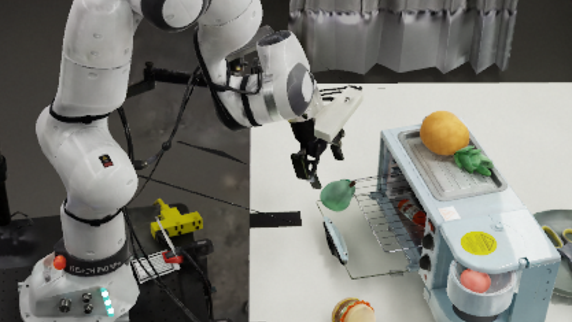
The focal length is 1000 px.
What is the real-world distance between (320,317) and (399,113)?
72.4cm

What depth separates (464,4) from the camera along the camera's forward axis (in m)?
3.786

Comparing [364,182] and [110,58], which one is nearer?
[110,58]

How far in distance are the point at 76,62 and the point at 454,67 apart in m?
2.591

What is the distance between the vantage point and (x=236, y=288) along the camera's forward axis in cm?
307.2

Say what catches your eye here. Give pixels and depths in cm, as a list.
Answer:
- light blue toaster oven [515,265]: 177.5 cm
- green toy [338,200]: 208.7 cm

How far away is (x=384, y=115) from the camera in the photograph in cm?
248.4

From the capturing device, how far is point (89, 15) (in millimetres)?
1513

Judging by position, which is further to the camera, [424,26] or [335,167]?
[424,26]

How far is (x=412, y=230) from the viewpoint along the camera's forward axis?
2103 millimetres

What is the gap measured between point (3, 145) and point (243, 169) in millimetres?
894

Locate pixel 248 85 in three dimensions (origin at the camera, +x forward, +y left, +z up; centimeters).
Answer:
(184.9, 6.9, 14.0)

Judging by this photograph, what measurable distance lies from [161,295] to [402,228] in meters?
0.522

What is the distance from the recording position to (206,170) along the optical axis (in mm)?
3529

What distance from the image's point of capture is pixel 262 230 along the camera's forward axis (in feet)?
7.024

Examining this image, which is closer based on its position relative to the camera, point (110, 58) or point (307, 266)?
point (110, 58)

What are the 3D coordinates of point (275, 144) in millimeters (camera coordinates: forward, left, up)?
(2384, 26, 39)

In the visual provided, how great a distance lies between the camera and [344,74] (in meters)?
4.030
